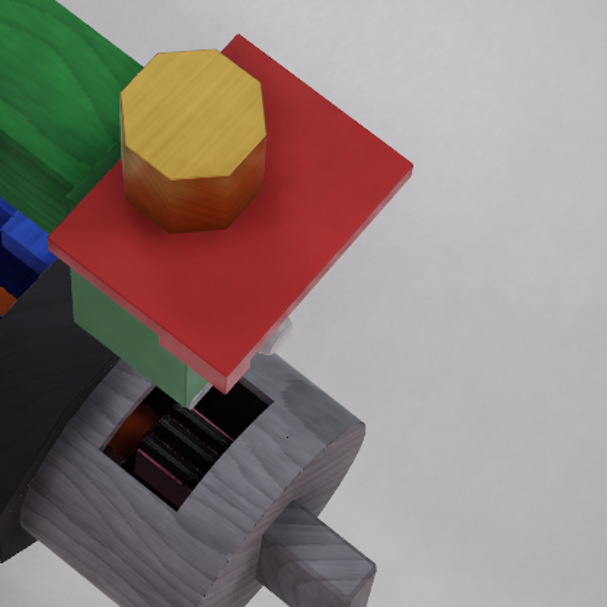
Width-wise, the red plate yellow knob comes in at 4.9 centimetres.
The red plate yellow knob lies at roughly 45.8 centimetres from the camera.
